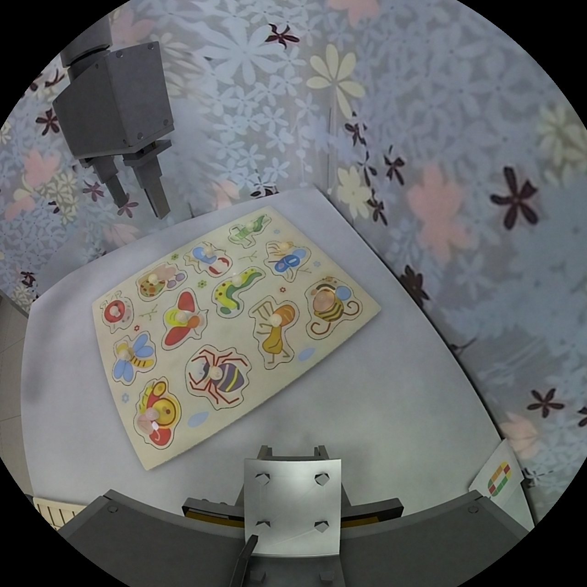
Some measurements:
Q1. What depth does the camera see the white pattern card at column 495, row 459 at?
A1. 142 mm.

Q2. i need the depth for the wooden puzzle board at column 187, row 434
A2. 165 mm.

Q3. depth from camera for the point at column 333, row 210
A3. 358 mm.

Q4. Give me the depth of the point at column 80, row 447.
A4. 136 mm.

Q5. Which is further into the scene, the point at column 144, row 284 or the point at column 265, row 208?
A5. The point at column 265, row 208.

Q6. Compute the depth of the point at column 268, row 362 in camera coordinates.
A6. 210 mm.

